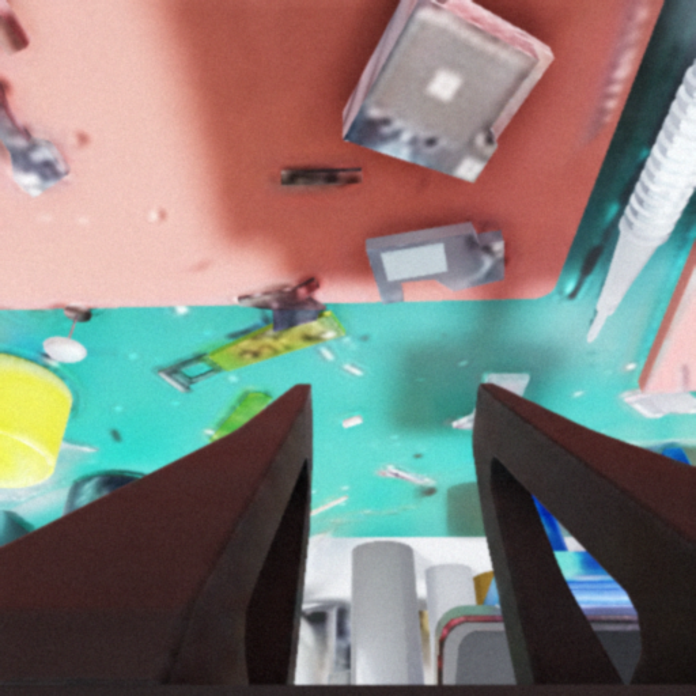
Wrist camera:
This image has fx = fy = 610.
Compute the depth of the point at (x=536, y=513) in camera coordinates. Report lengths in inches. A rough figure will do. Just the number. 4
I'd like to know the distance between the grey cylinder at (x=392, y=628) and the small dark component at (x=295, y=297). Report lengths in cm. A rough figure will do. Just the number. 19
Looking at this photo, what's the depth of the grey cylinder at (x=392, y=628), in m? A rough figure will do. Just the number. 0.28
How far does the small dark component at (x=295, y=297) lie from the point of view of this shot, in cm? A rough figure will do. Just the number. 15
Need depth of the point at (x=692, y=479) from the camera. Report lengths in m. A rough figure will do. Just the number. 0.06
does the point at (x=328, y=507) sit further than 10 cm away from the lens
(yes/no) Yes
